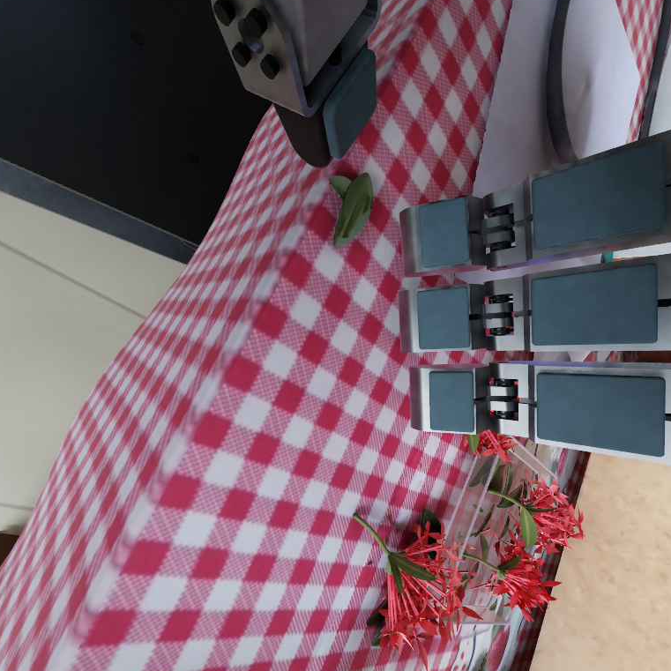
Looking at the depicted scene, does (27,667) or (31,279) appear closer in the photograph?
(27,667)

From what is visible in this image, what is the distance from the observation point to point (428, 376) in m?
0.125

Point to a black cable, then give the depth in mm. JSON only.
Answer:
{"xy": [555, 98], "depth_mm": 208}

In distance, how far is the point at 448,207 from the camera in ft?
0.393

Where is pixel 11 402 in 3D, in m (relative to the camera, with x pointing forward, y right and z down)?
(0.616, -0.628, 0.133)

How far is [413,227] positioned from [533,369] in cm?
6.5

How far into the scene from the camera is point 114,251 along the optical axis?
2.310ft

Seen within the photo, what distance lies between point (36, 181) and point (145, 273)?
28.5 cm

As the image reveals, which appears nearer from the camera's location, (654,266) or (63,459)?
(654,266)

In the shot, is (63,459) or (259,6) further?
(63,459)

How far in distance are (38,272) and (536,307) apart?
833 mm

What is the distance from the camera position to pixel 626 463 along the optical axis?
0.271 metres

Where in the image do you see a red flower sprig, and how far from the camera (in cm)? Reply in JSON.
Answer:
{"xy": [410, 566], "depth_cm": 15.3}

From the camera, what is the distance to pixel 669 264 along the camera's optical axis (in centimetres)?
9.3

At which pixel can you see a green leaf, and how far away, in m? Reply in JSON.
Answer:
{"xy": [350, 213], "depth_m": 0.130}

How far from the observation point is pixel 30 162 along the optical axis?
338 mm

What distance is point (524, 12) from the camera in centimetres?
19.4

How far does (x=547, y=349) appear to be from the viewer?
0.111 meters

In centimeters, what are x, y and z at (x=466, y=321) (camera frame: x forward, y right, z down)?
(12.0, 4.7, -0.4)

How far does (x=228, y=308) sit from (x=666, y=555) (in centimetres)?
34.4
